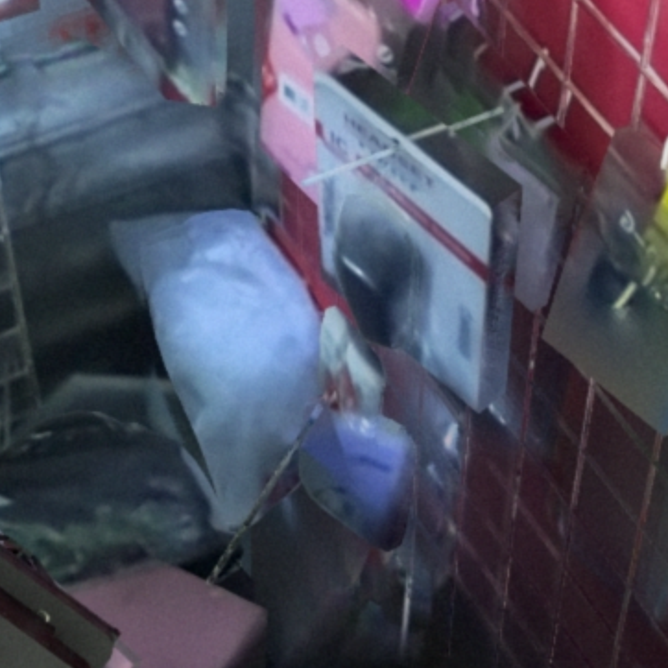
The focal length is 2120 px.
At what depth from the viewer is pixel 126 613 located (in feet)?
4.41

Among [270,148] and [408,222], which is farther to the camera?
[270,148]

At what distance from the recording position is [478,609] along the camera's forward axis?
4.580ft

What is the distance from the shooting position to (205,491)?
1.43 m

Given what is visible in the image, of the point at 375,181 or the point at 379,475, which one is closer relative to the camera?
the point at 375,181

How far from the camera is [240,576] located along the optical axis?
146.9 cm

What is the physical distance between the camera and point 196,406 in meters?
1.40

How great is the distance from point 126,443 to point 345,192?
409mm

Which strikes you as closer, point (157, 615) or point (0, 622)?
point (0, 622)

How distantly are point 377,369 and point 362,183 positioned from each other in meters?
0.14

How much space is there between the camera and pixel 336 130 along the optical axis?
1.05m

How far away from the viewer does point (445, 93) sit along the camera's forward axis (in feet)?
3.54

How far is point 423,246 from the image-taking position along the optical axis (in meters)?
1.05

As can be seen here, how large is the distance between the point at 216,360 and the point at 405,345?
0.29 meters

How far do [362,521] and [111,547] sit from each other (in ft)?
0.64

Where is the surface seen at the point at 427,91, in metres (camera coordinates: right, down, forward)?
(0.048, -0.125, 1.096)

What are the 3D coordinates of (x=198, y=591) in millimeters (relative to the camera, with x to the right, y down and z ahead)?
(-87, 164, 1360)
